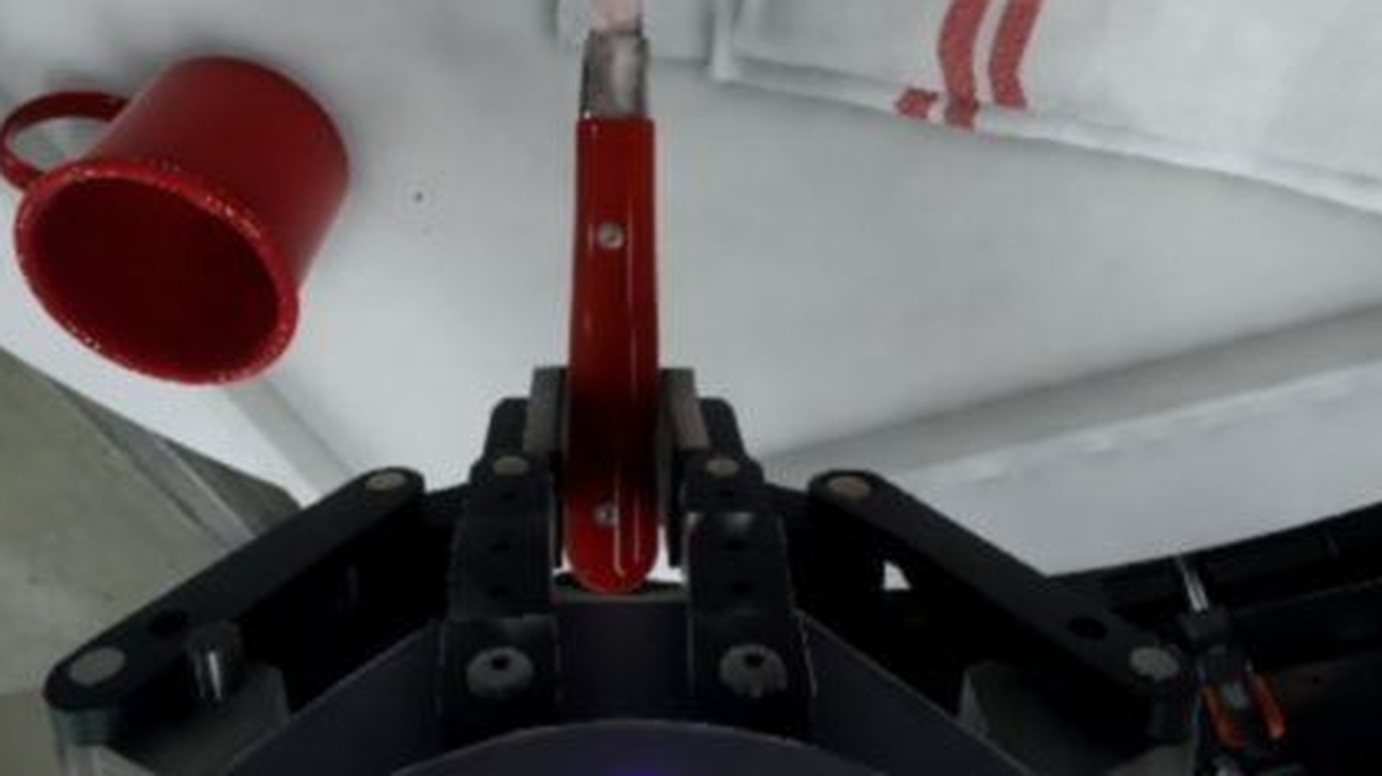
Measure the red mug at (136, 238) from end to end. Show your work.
Real size ≈ 10.8 cm
Edge pixels: (19, 268), (348, 186)
Apparent size = √((348 − 19)² + (268 − 186)²) = 339 px
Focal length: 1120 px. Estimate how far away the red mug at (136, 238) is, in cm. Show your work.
Distance = focal length × real size / apparent size = 1120 × 10.8 / 339 = 35.7 cm
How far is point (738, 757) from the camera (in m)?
0.077
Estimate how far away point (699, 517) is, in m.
0.147
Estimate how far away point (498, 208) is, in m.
0.419
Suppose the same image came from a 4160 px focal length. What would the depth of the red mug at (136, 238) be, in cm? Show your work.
Distance = focal length × real size / apparent size = 4160 × 10.8 / 339 = 132.5 cm
